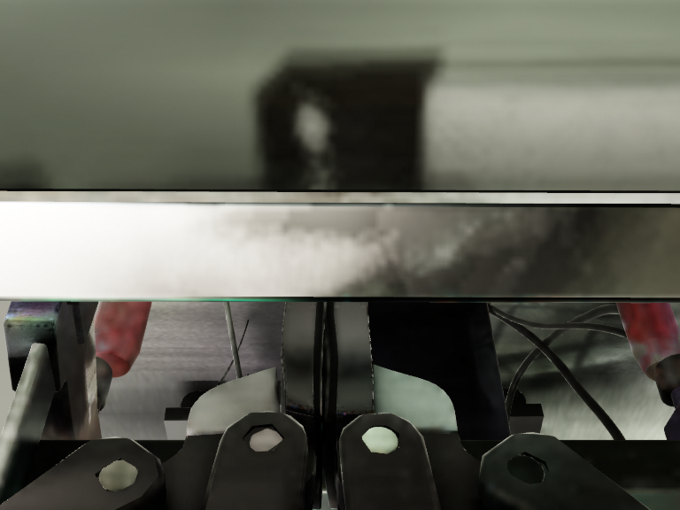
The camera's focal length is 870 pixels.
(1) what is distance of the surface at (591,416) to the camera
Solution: Roughly 152.1 cm.
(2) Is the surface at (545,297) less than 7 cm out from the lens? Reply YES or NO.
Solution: NO.
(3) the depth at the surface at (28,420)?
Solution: Roughly 23.5 cm.
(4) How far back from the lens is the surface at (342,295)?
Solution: Roughly 11.7 cm.
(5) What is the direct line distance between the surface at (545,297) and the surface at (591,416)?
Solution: Roughly 148.9 cm.
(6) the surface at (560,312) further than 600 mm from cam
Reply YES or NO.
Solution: YES.
